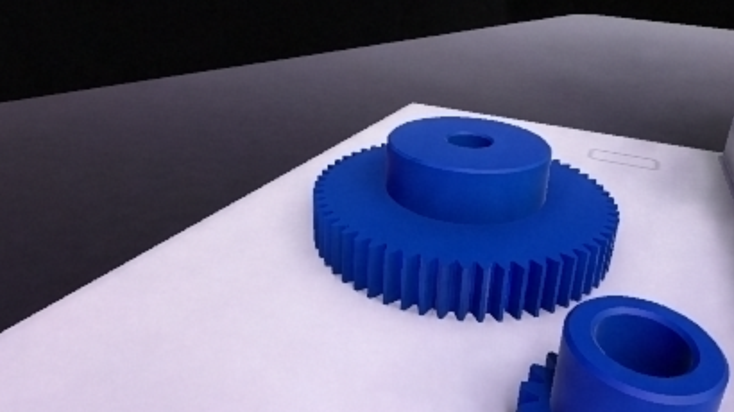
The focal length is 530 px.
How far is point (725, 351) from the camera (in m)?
0.08
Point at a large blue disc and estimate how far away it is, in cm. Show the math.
Position in the image: (452, 196)
Edge pixels: (313, 203), (615, 233)
Apparent size = sqrt((615 - 313)^2 + (233 - 203)^2) = 303 px
True size: about 5.6 cm
Depth = focal length * true size / apparent size = 530 * 5.6 / 303 = 9.8 cm
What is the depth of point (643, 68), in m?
0.35
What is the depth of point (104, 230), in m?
0.12
